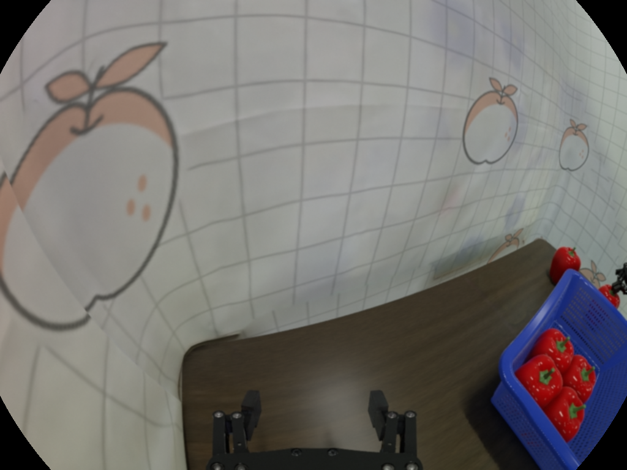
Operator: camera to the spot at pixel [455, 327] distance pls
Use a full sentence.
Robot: The spot at pixel [455, 327] appears at a camera distance of 14.0in.
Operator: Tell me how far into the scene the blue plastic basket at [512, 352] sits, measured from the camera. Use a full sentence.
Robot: The distance from the camera to the blue plastic basket at [512, 352] is 7.8in.
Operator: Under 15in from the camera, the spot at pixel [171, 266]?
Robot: yes
